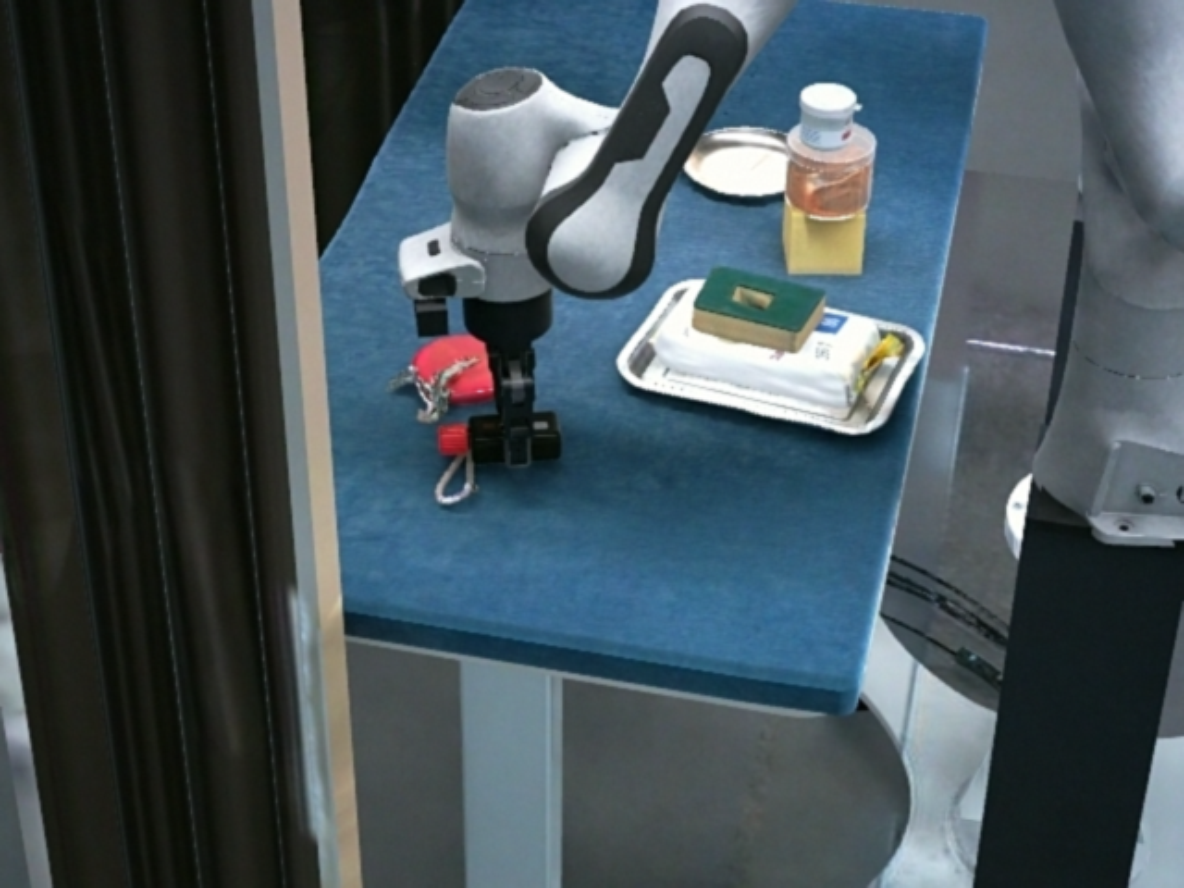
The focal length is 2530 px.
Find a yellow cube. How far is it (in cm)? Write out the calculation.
Location: (826, 252)
Edge pixels: (782, 236), (863, 242)
Apparent size = sqrt((863 - 782)^2 + (242 - 236)^2) = 81 px
Physical size: about 8.0 cm
Distance from the camera = focal length * physical size / apparent size = 2530 * 8.0 / 81 = 249.9 cm
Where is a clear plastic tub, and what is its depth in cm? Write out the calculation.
Location: (842, 198)
Edge pixels: (784, 183), (871, 193)
Apparent size = sqrt((871 - 784)^2 + (193 - 183)^2) = 88 px
Physical size: about 8.2 cm
Distance from the camera = focal length * physical size / apparent size = 2530 * 8.2 / 88 = 235.8 cm
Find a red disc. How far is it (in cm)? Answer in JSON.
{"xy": [456, 376], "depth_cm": 225.2}
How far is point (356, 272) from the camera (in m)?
2.418
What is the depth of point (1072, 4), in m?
1.851
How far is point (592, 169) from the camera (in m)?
1.879
